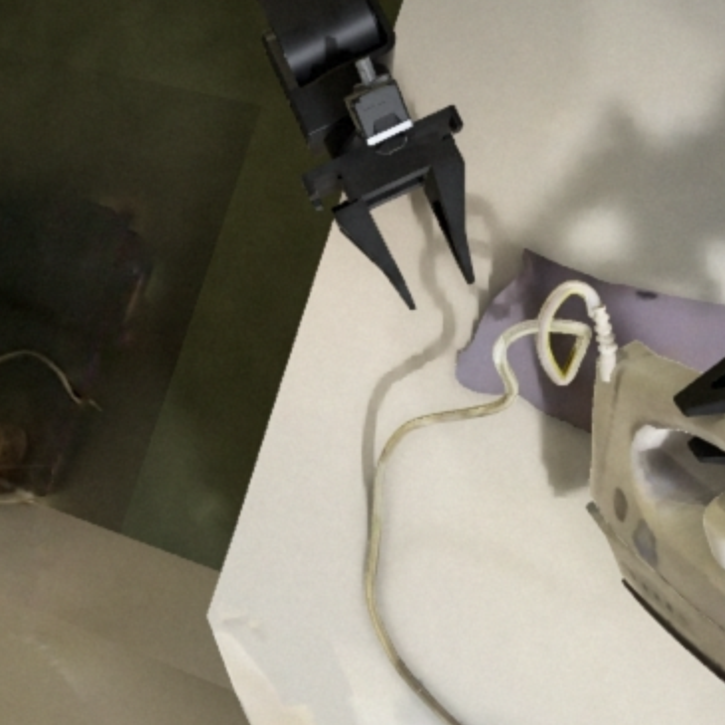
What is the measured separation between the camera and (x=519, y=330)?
0.369 metres

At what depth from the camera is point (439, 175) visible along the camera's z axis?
0.396 metres

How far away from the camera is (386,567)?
0.489 metres

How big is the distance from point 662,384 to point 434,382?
192 millimetres

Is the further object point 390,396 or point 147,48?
point 147,48

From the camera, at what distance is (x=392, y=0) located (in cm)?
138.0

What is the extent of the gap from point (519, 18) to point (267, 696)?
535 millimetres

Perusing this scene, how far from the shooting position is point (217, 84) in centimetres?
141.0

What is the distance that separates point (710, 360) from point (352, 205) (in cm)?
26.8

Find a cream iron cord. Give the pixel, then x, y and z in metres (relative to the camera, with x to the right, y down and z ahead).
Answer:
(577, 287), at (0.112, -0.040, 0.358)

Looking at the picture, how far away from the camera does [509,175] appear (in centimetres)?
50.6

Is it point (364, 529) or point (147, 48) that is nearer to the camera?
point (364, 529)

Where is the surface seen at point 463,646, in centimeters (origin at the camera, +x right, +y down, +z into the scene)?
(6.8, 19.1, 47.8)

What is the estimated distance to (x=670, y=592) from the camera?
1.126 feet

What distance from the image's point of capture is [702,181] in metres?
0.488

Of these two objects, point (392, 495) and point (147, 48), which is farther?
point (147, 48)

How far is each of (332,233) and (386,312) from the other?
0.075 metres

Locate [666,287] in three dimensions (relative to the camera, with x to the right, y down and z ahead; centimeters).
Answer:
(21.3, -5.4, 48.4)
